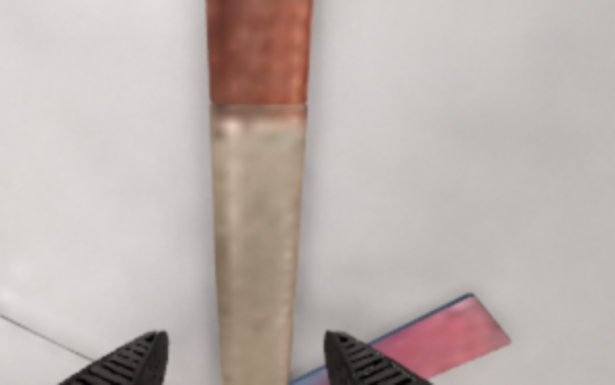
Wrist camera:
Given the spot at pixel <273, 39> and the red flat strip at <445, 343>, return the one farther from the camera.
red flat strip at <445, 343>

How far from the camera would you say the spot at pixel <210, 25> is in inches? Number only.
4.0

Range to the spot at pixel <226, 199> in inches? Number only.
4.6

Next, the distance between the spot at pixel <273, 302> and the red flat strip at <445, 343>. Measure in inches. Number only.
2.9

